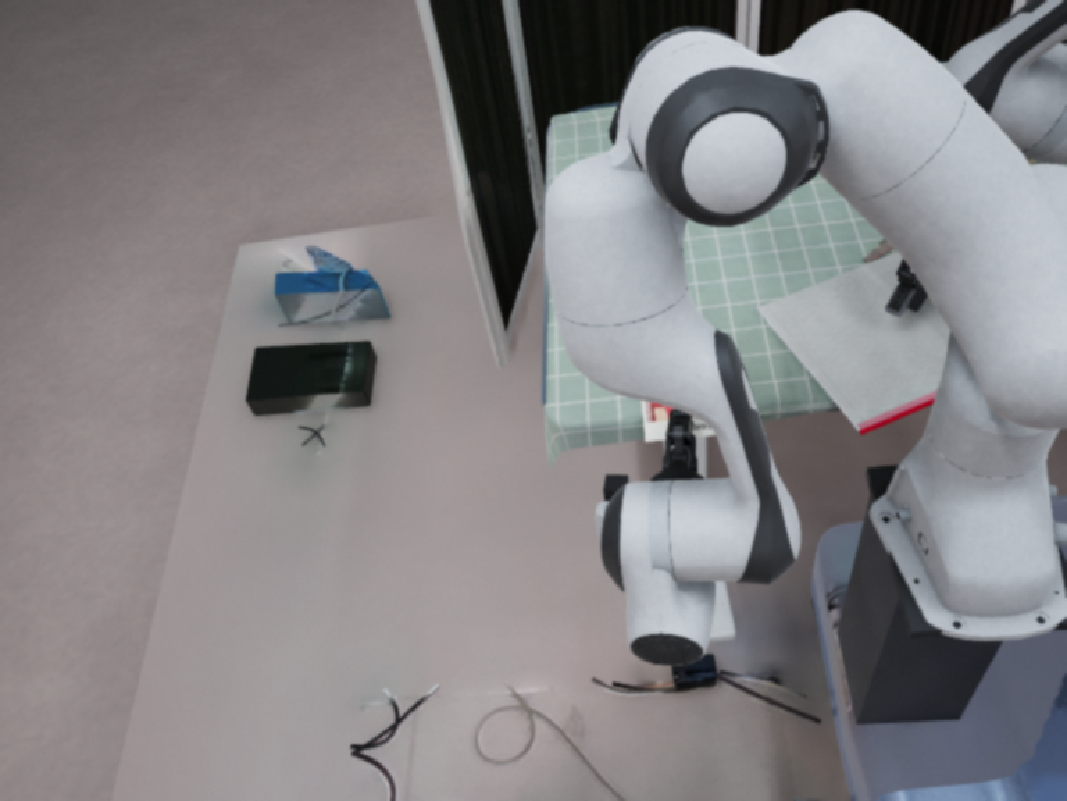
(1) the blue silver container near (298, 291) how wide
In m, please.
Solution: Around 0.13 metres.
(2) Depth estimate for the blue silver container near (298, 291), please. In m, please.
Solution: Around 2.37 metres.
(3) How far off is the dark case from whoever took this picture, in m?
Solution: Around 2.25 metres.
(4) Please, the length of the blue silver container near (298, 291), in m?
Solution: Around 0.28 metres.
